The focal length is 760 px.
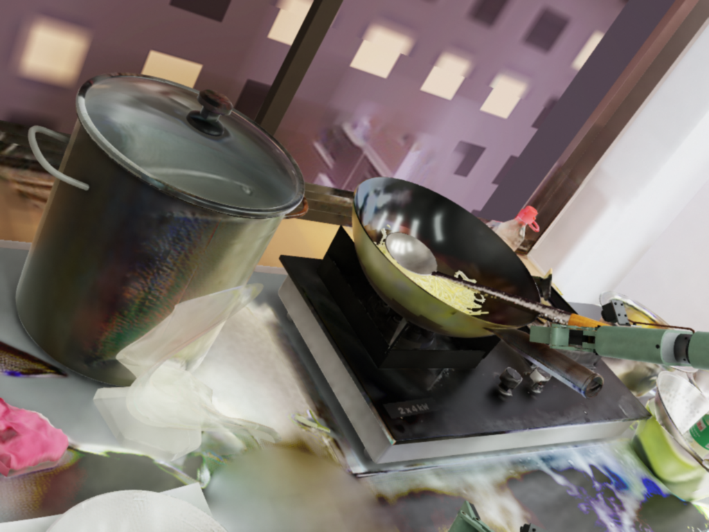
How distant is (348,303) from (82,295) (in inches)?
18.09

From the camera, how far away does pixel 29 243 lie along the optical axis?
49.36 inches

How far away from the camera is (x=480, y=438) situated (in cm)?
125.7

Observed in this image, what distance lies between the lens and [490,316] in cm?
132.6

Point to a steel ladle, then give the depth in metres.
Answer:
[406,256], 1.354 metres

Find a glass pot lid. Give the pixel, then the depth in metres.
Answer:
(239, 157), 0.968 metres

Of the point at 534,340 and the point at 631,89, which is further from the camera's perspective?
the point at 631,89

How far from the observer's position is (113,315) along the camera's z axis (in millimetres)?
966

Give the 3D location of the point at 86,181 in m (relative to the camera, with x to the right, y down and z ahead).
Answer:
(-0.321, -0.102, 0.909)

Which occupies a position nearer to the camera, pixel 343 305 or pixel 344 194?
pixel 343 305

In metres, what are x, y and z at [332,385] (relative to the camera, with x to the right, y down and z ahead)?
(-0.036, 0.195, 1.232)

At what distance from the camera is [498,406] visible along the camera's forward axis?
1.294m

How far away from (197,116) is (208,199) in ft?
0.488

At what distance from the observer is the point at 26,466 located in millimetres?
869

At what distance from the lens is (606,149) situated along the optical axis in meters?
2.155

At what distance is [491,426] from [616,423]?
16.69 inches

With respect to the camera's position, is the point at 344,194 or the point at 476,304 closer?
the point at 476,304

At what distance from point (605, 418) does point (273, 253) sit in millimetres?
744

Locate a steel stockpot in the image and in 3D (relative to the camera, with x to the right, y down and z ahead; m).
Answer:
[84, 262], at (-0.337, -0.004, 0.942)

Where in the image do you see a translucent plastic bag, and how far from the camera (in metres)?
[165,429], 0.991 metres

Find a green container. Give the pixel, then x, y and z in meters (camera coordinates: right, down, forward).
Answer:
(647,435), at (0.617, 0.357, 1.596)

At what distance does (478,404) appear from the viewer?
4.168 feet
